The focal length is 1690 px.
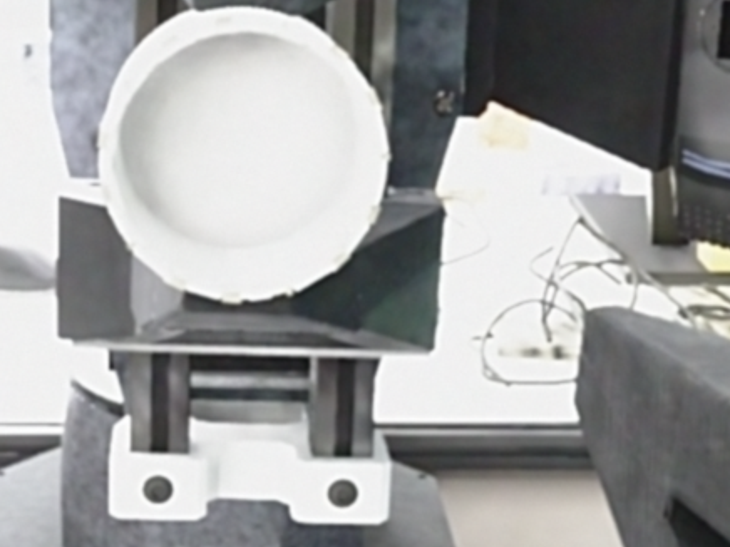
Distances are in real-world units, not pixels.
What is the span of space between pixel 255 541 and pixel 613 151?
1.201 ft

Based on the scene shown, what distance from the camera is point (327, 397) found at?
274 mm

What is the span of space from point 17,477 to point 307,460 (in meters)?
0.507

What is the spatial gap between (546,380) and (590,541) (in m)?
0.189

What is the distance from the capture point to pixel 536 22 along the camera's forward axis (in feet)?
1.060

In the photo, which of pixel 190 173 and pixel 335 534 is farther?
pixel 335 534

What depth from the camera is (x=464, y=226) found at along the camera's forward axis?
51.31 inches

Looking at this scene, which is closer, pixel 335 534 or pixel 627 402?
pixel 627 402

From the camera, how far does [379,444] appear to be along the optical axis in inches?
11.19

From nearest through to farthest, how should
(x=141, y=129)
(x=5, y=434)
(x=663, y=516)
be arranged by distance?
(x=663, y=516) → (x=141, y=129) → (x=5, y=434)

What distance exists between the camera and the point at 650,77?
32.8 centimetres

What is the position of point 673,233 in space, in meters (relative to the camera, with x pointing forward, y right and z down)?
(1.241, 0.219, -0.028)

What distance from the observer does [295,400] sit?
0.994ft

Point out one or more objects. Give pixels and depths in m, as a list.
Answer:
- white bottle cap (190, 186): 0.194 m
- desk cables (499, 380): 0.985 m

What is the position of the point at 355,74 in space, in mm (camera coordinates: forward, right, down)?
(176, -1, -21)

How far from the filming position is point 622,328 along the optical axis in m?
0.155

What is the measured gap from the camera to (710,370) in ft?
0.455
